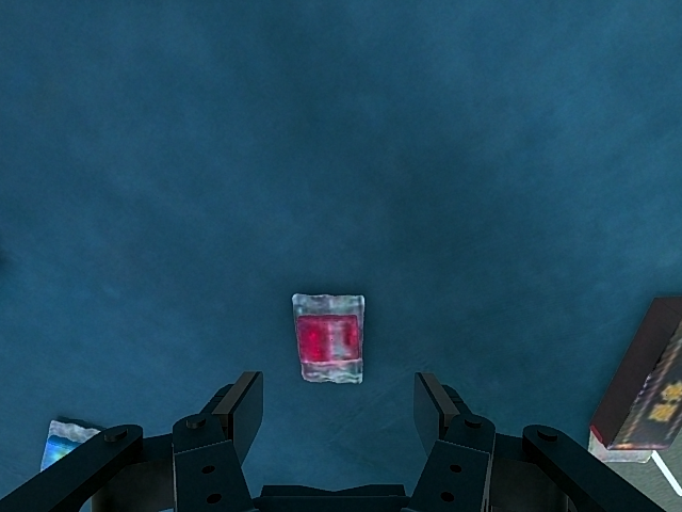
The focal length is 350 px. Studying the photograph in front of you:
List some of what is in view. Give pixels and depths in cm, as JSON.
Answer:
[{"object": "dark open box", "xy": [651, 362], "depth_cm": 20.6}, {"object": "pink wrapped candy", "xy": [333, 342], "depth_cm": 21.2}]

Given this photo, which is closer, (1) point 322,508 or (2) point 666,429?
(1) point 322,508

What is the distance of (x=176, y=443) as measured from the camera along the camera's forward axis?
91mm

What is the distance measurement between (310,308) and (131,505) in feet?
0.414

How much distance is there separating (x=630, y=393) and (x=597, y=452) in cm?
6.9

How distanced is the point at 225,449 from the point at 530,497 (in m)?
0.079

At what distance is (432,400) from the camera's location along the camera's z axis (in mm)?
116

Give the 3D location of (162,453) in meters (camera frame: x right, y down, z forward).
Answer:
(-0.047, 0.052, 0.095)

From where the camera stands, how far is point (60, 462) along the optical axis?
0.275ft

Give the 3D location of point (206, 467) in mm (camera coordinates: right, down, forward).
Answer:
(-28, 44, 74)

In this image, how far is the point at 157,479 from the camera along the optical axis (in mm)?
93

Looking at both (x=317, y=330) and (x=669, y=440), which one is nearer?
(x=317, y=330)

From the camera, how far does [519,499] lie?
91 mm

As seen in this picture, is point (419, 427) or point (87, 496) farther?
point (419, 427)

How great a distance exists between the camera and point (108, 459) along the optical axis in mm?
85

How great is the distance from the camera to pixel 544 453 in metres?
0.085

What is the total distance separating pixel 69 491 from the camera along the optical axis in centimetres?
7.5
